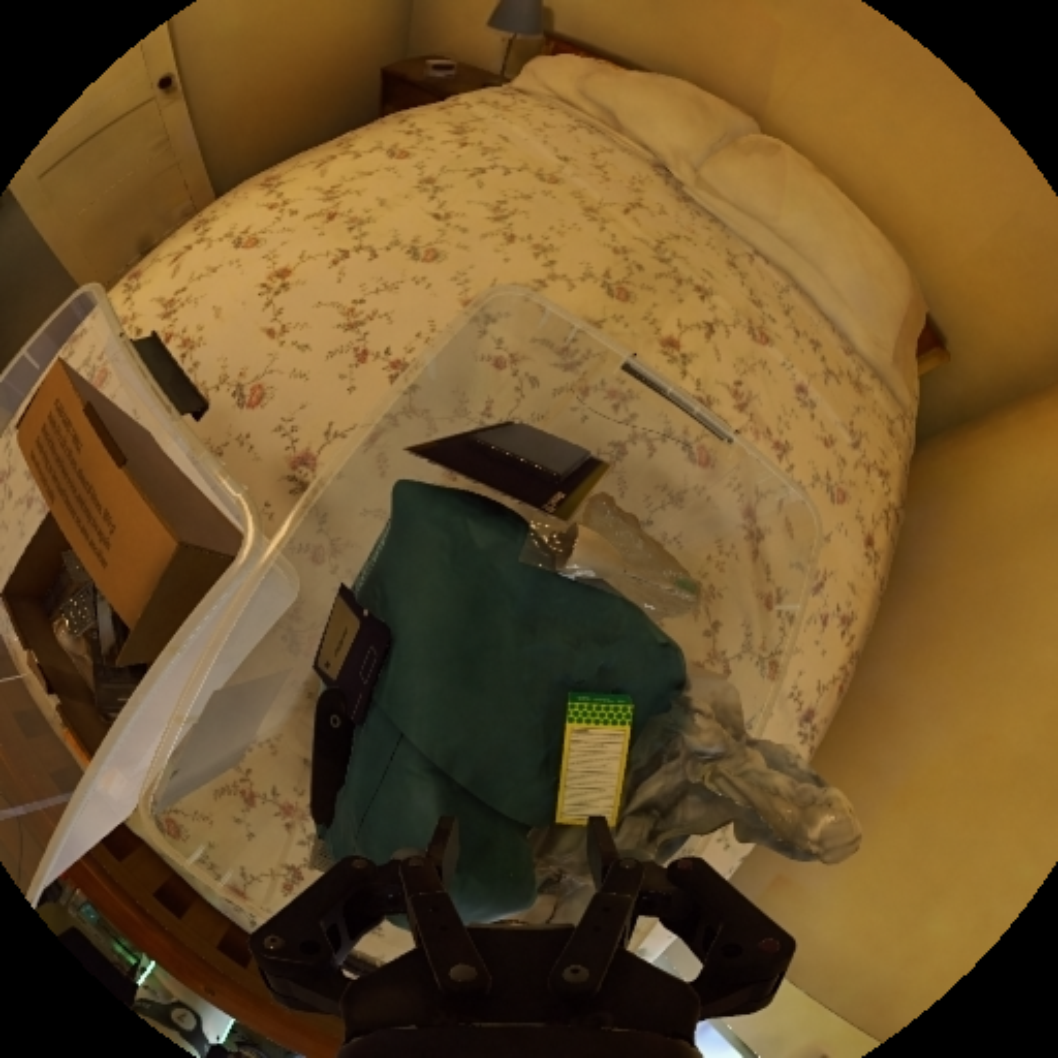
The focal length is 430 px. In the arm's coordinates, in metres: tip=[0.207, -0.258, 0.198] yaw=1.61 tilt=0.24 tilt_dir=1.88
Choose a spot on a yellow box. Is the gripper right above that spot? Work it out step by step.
Yellow box: at (589, 790)
Where the gripper would land: (488, 757)
Gap right in the picture ≈ 0.072 m
Gap up in the picture ≈ -0.032 m
Picture right, in the arm's axes = (cos(yaw), sin(yaw)) = (cos(1.61), sin(1.61)) = (-0.039, 0.999)
Picture up, in the arm's axes = (-sin(yaw), cos(yaw)) = (-0.999, -0.039)
Move = gap right * picture right + gap up * picture up = 0.072 * (-0.039, 0.999) + (-0.032) * (-0.999, -0.039) = (0.029, 0.073) m
Goal = tip + move = (0.207, -0.258) + (0.029, 0.073) = (0.236, -0.185) m
Length of the move = sqrt(0.029^2 + 0.073^2) = 0.079 m
Lined up (within 0.02 m)? 0.079 >= 0.02, so no
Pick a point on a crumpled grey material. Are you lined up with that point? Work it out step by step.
Crumpled grey material: at (662, 800)
Where the gripper would land: (488, 757)
Gap right in the picture ≈ 0.140 m
Gap up in the picture ≈ -0.060 m
Picture right, in the arm's axes = (cos(yaw), sin(yaw)) = (cos(1.61), sin(1.61)) = (-0.039, 0.999)
Picture up, in the arm's axes = (-sin(yaw), cos(yaw)) = (-0.999, -0.039)
Move = gap right * picture right + gap up * picture up = 0.140 * (-0.039, 0.999) + (-0.060) * (-0.999, -0.039) = (0.054, 0.142) m
Goal = tip + move = (0.207, -0.258) + (0.054, 0.142) = (0.261, -0.116) m
Length of the move = sqrt(0.054^2 + 0.142^2) = 0.152 m
Lined up (within 0.02 m)? 0.152 >= 0.02, so no
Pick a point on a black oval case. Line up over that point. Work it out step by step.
Black oval case: at (331, 711)
Where the gripper would land: (488, 757)
Gap right in the picture ≈ -0.118 m
Gap up in the picture ≈ 0.017 m
Picture right, in the arm's axes = (cos(yaw), sin(yaw)) = (cos(1.61), sin(1.61)) = (-0.039, 0.999)
Picture up, in the arm's axes = (-sin(yaw), cos(yaw)) = (-0.999, -0.039)
Move = gap right * picture right + gap up * picture up = -0.118 * (-0.039, 0.999) + 0.017 * (-0.999, -0.039) = (-0.012, -0.119) m
Goal = tip + move = (0.207, -0.258) + (-0.012, -0.119) = (0.195, -0.377) m
Length of the move = sqrt((-0.012)^2 + (-0.119)^2) = 0.120 m
Lined up to begin with (within 0.02 m)? 0.120 >= 0.02, so no
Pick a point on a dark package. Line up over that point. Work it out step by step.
Dark package: at (501, 461)
Where the gripper would land: (488, 757)
Gap right in the picture ≈ 0.013 m
Gap up in the picture ≈ 0.218 m
Picture right, in the arm's axes = (cos(yaw), sin(yaw)) = (cos(1.61), sin(1.61)) = (-0.039, 0.999)
Picture up, in the arm's axes = (-sin(yaw), cos(yaw)) = (-0.999, -0.039)
Move = gap right * picture right + gap up * picture up = 0.013 * (-0.039, 0.999) + 0.218 * (-0.999, -0.039) = (-0.218, 0.004) m
Goal = tip + move = (0.207, -0.258) + (-0.218, 0.004) = (-0.011, -0.254) m
Length of the move = sqrt((-0.218)^2 + 0.004^2) = 0.218 m
Lined up to begin with (within 0.02 m)? 0.218 >= 0.02, so no
